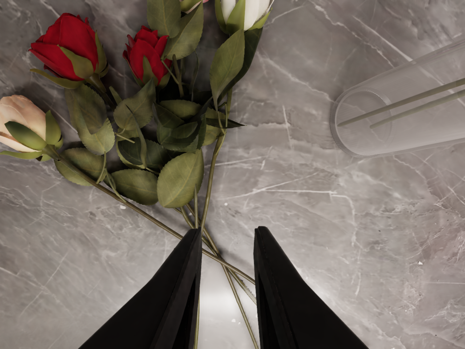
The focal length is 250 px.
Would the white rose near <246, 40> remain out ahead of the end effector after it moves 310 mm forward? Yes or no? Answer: no
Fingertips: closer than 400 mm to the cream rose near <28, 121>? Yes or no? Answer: yes
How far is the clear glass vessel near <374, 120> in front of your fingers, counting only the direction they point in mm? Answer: approximately 145 mm
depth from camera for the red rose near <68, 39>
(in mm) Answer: approximately 211 mm
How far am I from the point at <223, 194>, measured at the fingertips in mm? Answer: approximately 178 mm
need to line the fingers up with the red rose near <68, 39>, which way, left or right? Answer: left
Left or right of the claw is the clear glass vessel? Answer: right
